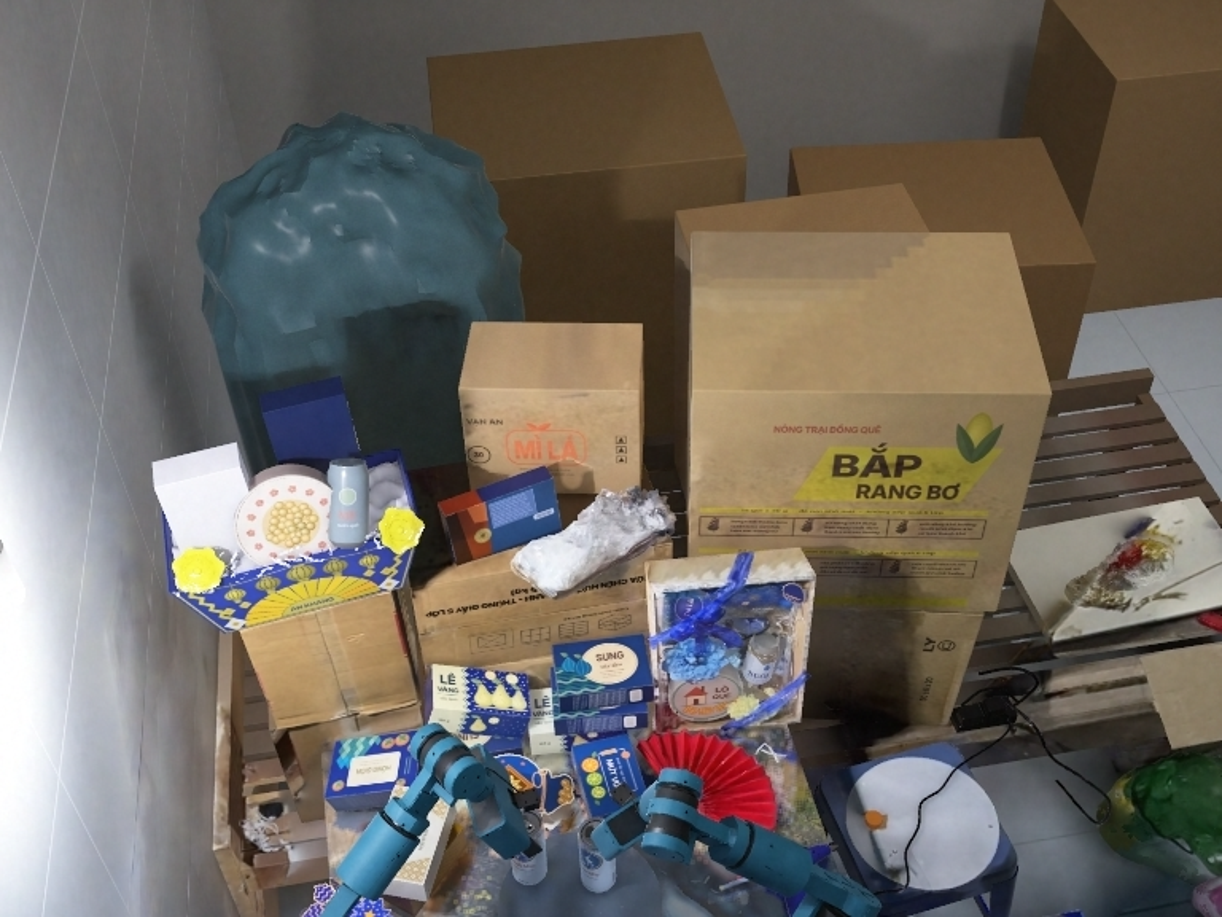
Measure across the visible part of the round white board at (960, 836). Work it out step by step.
Physical size ≈ 12.8 cm
Opposite edges: (919, 824), (997, 848)
Apparent size = √((997 − 919)² + (848 − 824)²) = 82 px
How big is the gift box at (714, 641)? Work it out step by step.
Physical size ≈ 25.2 cm
Opposite edges: (651, 647), (809, 634)
Apparent size = √((809 − 651)² + (647 − 634)²) = 159 px
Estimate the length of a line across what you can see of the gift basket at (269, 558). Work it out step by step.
Physical size ≈ 36.2 cm
Opposite edges: (164, 534), (405, 472)
Apparent size = √((405 − 164)² + (534 − 472)²) = 249 px
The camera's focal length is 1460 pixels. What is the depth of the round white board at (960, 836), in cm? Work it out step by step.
Distance = focal length × physical size / apparent size = 1460 × 12.8 / 82 = 227.9 cm
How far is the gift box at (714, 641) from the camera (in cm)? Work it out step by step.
Distance = focal length × physical size / apparent size = 1460 × 25.2 / 159 = 231.4 cm
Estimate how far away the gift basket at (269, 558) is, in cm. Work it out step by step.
Distance = focal length × physical size / apparent size = 1460 × 36.2 / 249 = 212.3 cm
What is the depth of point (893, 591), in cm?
240.8
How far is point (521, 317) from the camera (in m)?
2.60
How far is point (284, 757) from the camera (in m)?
2.43
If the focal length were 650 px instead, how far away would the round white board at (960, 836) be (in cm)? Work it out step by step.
Distance = focal length × physical size / apparent size = 650 × 12.8 / 82 = 101.5 cm
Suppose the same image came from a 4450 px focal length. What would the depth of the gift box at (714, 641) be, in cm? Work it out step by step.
Distance = focal length × physical size / apparent size = 4450 × 25.2 / 159 = 705.3 cm
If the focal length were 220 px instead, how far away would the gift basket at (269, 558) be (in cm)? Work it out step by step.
Distance = focal length × physical size / apparent size = 220 × 36.2 / 249 = 32.0 cm
